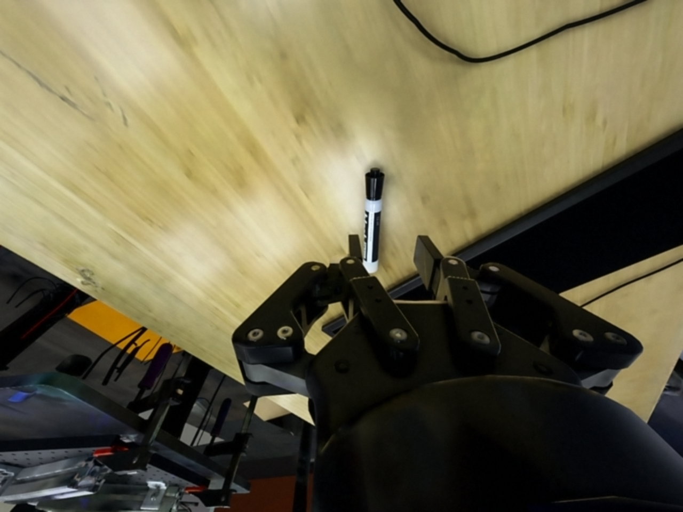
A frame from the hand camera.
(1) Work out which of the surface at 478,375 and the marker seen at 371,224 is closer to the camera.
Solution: surface at 478,375
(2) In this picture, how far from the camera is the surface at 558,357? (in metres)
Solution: 0.084
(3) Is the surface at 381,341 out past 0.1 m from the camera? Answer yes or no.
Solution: no
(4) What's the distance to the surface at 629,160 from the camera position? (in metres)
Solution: 0.212
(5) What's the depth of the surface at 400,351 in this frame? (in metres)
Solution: 0.071
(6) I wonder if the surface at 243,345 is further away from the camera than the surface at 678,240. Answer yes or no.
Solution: no
